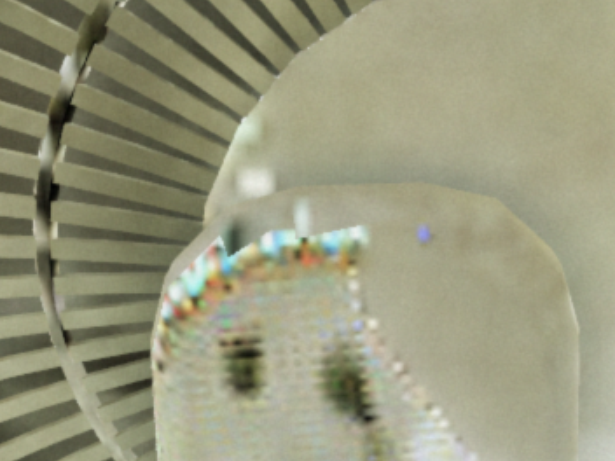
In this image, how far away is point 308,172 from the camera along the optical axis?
111 mm

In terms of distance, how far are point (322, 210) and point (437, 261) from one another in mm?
15

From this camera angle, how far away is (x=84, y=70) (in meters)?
0.108

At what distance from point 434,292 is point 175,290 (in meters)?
0.031

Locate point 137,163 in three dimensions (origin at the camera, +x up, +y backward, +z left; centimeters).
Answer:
(0.9, -11.3, 2.2)

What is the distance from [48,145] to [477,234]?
0.183ft

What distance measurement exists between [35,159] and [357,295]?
46 millimetres

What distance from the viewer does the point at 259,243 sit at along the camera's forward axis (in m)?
0.098

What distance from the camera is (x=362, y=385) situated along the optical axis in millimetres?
102

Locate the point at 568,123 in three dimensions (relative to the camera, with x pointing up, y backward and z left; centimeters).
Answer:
(1.4, -10.7, -3.4)

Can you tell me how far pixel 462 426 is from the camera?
0.338 feet

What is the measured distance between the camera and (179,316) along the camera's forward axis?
101 millimetres

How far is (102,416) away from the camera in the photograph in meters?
0.128

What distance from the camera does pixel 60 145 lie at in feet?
0.368

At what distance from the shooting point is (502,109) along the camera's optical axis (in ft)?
0.349

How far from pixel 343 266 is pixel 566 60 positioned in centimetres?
3.8

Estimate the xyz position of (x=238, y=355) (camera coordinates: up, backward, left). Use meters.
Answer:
(-0.015, -0.102, 0.008)
